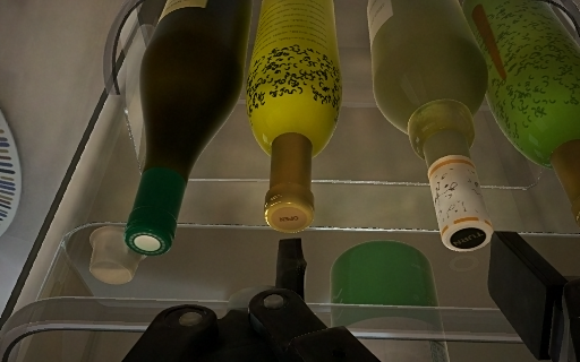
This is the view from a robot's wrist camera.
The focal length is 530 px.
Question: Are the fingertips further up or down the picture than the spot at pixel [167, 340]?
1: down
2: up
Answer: 2

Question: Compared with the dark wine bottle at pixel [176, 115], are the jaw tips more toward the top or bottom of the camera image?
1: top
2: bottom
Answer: 2

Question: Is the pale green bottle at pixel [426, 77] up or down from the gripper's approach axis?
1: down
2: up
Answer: 2

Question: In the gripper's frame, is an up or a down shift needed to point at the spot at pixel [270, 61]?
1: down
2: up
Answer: 2

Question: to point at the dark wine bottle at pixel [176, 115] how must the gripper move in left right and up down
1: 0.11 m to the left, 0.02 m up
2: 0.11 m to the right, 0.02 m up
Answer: 1

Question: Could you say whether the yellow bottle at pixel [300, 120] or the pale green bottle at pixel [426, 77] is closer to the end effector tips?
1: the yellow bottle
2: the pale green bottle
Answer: 1

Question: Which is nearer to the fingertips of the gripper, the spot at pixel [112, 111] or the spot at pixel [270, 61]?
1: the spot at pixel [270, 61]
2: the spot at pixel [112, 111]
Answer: 1

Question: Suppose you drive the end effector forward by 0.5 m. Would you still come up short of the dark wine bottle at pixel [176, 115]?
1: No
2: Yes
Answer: 1

